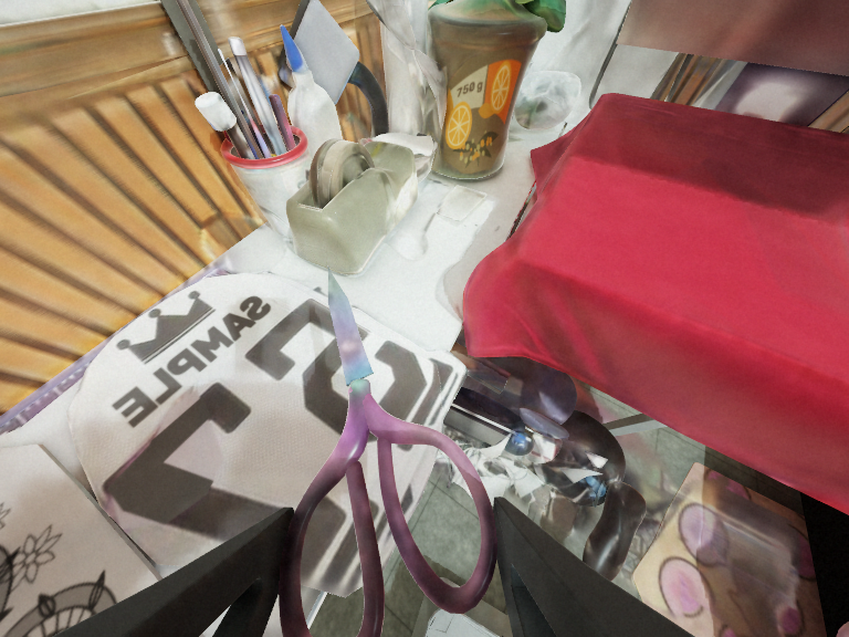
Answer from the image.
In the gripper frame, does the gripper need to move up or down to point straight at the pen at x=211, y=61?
up
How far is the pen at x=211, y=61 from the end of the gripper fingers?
347 mm
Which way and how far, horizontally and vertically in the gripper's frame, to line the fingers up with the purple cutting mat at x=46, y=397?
left: 317 mm, then down: 15 mm
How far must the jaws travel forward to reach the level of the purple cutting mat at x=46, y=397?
137 mm
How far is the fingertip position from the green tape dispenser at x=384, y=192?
302 mm
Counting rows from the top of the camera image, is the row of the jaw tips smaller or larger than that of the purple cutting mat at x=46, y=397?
larger
